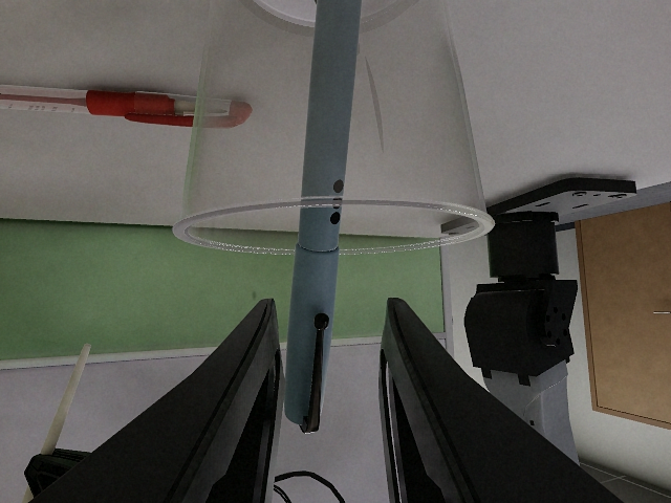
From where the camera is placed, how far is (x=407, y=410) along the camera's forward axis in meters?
0.069

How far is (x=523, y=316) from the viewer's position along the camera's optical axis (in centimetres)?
34.2

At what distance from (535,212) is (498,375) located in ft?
0.510

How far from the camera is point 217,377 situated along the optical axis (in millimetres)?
65

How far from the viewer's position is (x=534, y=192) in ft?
1.105

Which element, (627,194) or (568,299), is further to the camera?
(568,299)

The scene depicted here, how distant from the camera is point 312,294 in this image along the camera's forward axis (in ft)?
0.396

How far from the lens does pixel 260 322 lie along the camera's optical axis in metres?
0.086

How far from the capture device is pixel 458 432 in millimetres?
53

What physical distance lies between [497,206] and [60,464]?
1.291 feet

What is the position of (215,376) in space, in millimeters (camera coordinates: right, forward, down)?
(-20, 66, 20)

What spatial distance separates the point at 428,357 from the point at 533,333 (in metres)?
0.314

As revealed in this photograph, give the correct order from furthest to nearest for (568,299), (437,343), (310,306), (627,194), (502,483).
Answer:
(568,299)
(627,194)
(310,306)
(437,343)
(502,483)

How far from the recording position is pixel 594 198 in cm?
33.0

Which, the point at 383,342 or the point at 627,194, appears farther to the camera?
the point at 627,194

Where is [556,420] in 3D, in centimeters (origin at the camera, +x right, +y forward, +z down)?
(19.7, 36.1, 15.1)
